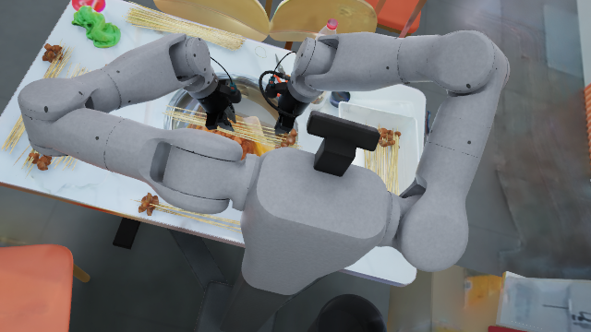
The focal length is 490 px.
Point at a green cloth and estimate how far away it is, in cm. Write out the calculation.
Position in the image: (90, 17)
Edge pixels: (76, 12), (116, 44)
Apparent size = sqrt((116 - 76)^2 + (44 - 12)^2) = 51 px
True size: about 15.9 cm
Distance from the camera = focal length * true size / apparent size = 490 * 15.9 / 51 = 152.8 cm
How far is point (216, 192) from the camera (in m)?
0.751
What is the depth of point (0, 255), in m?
1.418
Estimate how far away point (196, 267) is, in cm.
181.4
